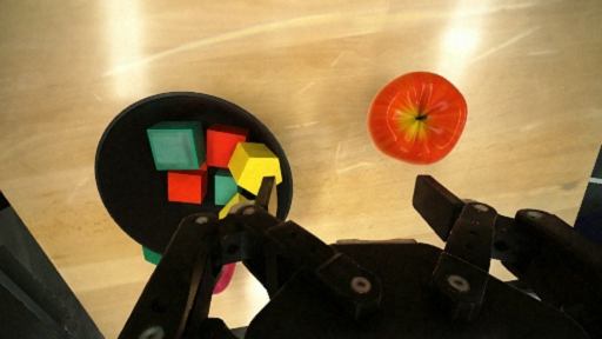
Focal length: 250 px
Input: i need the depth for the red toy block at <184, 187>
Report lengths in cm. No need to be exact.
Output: 26 centimetres
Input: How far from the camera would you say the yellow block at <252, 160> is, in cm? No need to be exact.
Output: 21 centimetres
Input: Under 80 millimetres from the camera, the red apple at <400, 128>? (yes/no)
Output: No
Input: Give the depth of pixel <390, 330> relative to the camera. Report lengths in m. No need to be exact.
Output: 0.06 metres
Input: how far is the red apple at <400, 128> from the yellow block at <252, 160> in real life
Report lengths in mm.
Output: 123 millimetres
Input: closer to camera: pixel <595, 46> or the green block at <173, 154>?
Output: The green block at <173, 154>
